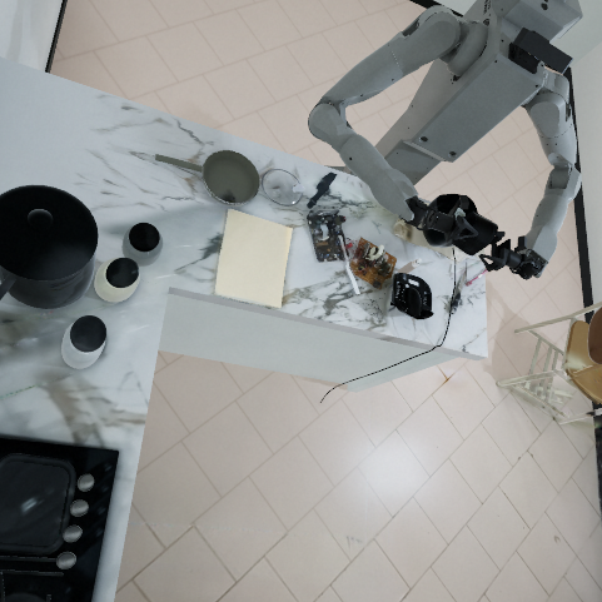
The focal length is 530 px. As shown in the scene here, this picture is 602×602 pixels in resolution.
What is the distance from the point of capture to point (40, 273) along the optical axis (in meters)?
1.262

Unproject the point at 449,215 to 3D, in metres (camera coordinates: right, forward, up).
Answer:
(0.475, 1.709, 0.269)

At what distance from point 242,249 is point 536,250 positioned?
40.41 inches

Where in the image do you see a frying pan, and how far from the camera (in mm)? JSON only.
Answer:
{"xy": [240, 187], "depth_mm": 1849}

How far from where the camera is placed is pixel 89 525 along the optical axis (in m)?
1.350

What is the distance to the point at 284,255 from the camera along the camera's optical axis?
1825mm

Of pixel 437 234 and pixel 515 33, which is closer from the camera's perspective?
pixel 515 33

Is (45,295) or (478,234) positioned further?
(478,234)

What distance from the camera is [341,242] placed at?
192.8 cm

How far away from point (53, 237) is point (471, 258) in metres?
1.551

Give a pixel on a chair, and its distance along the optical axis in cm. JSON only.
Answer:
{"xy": [597, 358], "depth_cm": 270.6}

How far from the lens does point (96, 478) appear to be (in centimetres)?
139.1

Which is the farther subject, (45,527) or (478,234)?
(478,234)

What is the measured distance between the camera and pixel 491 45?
155.9 cm

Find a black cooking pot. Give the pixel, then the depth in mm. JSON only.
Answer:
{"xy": [55, 244], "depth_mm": 1277}

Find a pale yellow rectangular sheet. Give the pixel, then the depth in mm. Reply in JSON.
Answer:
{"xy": [252, 239], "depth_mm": 1799}

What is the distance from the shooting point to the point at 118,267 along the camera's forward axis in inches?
59.12

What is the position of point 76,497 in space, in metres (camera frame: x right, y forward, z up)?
(-0.576, 1.359, -0.507)

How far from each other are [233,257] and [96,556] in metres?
0.943

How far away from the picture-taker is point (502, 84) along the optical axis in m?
1.597

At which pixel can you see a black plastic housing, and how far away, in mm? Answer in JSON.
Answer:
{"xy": [488, 234], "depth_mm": 1745}

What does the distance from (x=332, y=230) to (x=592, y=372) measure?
2.004 m
